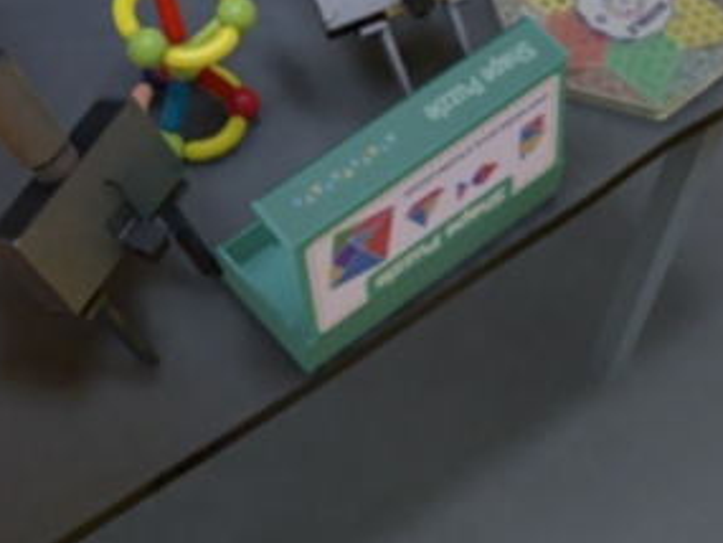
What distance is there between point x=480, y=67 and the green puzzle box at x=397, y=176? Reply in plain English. A straight line from point x=480, y=67 to the green puzzle box at x=397, y=176 would be 131 mm long.
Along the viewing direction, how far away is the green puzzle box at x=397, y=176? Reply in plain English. The distance from the camera to the green puzzle box at x=397, y=176 is 1109 mm.
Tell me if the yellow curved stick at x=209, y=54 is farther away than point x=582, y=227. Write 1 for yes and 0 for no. 0
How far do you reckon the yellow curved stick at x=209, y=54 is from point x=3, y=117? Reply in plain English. distance from the yellow curved stick at x=209, y=54 to point x=3, y=117 is roughly 212 mm
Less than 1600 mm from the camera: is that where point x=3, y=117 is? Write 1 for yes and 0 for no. 1
